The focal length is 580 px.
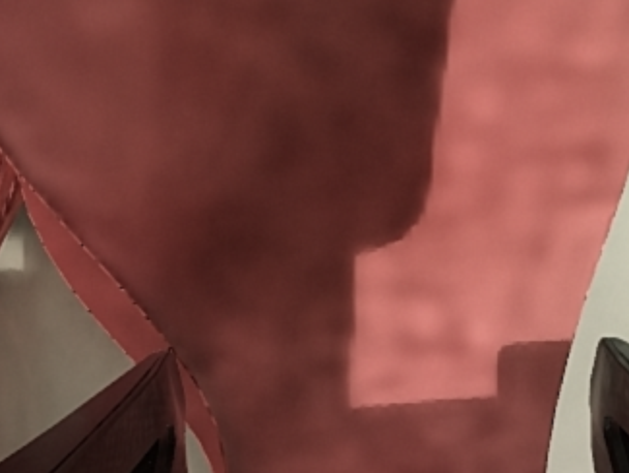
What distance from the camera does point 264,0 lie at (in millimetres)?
66

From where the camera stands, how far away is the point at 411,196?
7.6cm

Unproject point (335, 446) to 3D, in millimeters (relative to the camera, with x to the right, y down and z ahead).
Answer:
(5, 31, 92)

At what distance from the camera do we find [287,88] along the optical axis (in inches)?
2.74

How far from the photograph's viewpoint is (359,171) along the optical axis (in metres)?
0.07

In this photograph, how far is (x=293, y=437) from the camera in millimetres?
91

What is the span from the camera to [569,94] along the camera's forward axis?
2.75 inches

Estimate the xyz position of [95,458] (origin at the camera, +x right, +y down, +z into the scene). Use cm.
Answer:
(-2.4, 2.5, 7.3)

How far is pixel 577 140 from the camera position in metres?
0.07

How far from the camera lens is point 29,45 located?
6.8 centimetres

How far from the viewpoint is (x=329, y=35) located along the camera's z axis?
6.7 cm
